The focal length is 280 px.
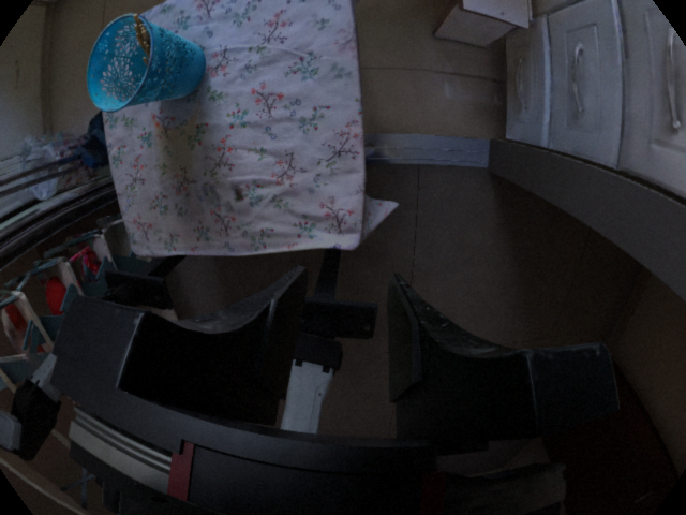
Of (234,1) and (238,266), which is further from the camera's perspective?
(238,266)

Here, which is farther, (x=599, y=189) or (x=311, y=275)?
(x=311, y=275)

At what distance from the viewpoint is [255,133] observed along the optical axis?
0.38 m

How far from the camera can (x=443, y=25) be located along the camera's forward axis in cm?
50.2

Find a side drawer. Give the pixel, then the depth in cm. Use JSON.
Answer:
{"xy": [598, 112], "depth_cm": 28.1}

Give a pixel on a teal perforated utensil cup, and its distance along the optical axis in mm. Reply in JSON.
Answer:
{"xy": [168, 42], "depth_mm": 222}

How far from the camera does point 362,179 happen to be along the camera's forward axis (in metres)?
0.41

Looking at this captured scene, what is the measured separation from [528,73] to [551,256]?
73.9cm

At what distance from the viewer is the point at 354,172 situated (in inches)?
15.81

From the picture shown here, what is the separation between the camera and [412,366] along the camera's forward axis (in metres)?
0.08

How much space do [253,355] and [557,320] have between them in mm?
1479

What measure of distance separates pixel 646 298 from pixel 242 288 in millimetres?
2063

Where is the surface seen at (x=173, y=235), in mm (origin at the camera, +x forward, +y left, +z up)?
(469, 331, 43)

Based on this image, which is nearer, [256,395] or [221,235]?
[256,395]

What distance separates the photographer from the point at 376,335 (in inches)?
43.93

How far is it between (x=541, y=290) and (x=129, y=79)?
1.43 meters

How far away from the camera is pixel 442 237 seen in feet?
2.94

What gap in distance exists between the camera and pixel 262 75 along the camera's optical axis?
34.1 centimetres

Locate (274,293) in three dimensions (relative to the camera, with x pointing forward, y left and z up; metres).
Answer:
(0.101, 0.025, -0.013)
